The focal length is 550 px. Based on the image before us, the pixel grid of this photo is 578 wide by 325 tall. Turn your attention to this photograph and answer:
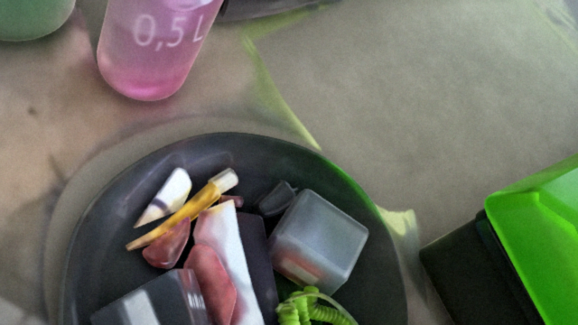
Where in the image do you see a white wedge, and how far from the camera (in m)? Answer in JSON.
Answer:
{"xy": [181, 180], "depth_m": 0.354}

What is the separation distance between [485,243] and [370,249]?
80mm

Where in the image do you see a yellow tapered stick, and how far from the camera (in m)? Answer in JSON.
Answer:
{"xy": [209, 199], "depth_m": 0.357}

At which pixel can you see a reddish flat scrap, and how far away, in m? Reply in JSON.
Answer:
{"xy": [209, 274], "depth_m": 0.319}

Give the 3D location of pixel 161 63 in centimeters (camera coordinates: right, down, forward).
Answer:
(-8.0, -6.2, 34.1)

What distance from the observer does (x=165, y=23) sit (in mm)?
308

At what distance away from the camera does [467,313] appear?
1.310ft

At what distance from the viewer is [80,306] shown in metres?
0.299

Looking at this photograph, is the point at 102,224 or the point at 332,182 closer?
the point at 102,224

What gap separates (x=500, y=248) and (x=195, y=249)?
19.5cm

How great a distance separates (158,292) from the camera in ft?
0.933

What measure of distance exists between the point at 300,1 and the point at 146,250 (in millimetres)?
248

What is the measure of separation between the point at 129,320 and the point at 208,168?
0.125 m

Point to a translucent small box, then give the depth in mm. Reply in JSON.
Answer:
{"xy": [297, 254], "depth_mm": 350}

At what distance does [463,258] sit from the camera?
0.389 meters

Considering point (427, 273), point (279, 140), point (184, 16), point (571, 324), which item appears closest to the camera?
point (184, 16)

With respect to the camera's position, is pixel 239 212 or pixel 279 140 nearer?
pixel 239 212

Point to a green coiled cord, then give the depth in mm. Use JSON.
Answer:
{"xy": [298, 303], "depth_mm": 350}

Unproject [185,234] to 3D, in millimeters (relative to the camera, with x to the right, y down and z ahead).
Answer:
(-64, 44, 336)

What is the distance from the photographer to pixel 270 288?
1.131 ft

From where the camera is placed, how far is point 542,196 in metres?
0.332

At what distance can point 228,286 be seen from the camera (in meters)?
0.316
